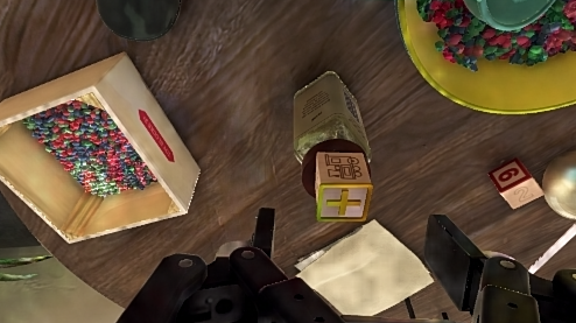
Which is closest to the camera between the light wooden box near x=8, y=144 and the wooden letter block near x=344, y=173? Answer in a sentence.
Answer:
From the camera's viewpoint, the closer of the light wooden box near x=8, y=144 and the wooden letter block near x=344, y=173 is the wooden letter block.
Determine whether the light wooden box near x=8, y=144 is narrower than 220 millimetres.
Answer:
Yep.
